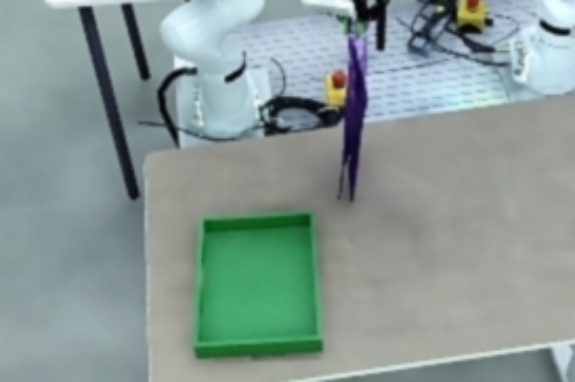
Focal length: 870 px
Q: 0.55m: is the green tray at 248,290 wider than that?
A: No.
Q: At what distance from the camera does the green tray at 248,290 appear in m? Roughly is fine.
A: Approx. 1.7m.
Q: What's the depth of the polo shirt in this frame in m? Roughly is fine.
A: Approx. 1.5m.
